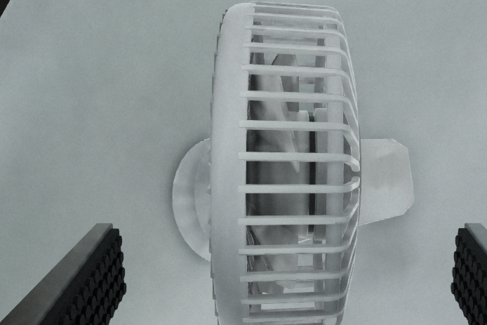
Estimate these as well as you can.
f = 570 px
the surface at (340, 24) offset above or below gripper aim (wrist camera)	6.1 centimetres up
forward distance from the gripper tips along the approach axis to the small white desk fan	3.5 centimetres
fingertip-to-surface at (340, 24) lateral offset	1.8 centimetres to the right
the surface at (340, 24) forward distance from tips along the approach axis	3.9 centimetres
